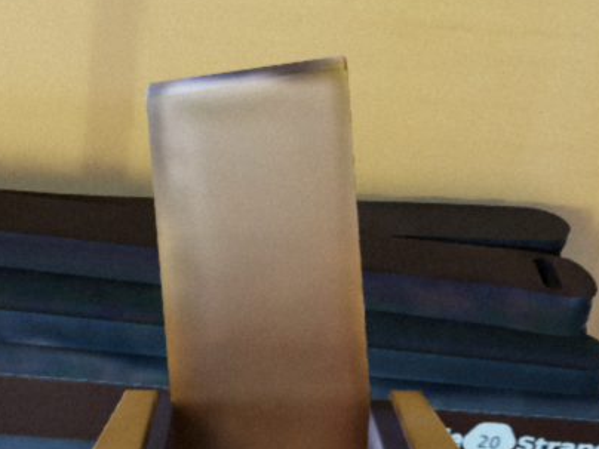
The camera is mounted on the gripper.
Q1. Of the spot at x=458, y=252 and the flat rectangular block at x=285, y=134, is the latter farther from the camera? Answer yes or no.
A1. no

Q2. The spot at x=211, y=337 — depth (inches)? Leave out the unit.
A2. 5.4

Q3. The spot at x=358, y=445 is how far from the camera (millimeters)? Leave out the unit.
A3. 145

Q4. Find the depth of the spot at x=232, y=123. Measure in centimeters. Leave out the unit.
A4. 12.2

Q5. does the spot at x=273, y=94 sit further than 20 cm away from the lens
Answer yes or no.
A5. no

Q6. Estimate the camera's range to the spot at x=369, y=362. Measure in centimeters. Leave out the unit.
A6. 29.1

